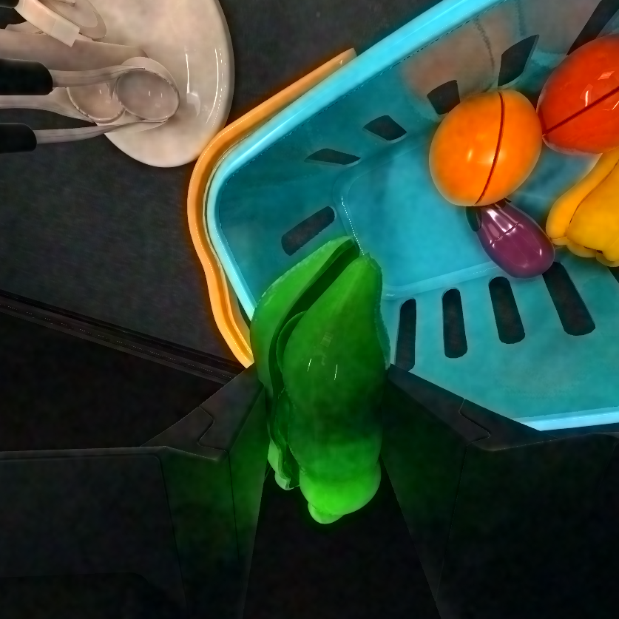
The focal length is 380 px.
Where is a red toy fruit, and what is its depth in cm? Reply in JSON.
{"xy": [591, 72], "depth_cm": 17.4}
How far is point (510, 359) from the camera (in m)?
0.215
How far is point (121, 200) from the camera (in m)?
0.356
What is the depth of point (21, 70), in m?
0.168
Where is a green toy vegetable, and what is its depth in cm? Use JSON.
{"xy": [355, 352], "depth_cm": 7.2}
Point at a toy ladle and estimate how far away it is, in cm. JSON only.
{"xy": [145, 100], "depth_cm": 26.2}
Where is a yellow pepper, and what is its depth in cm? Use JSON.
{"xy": [601, 220], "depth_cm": 19.5}
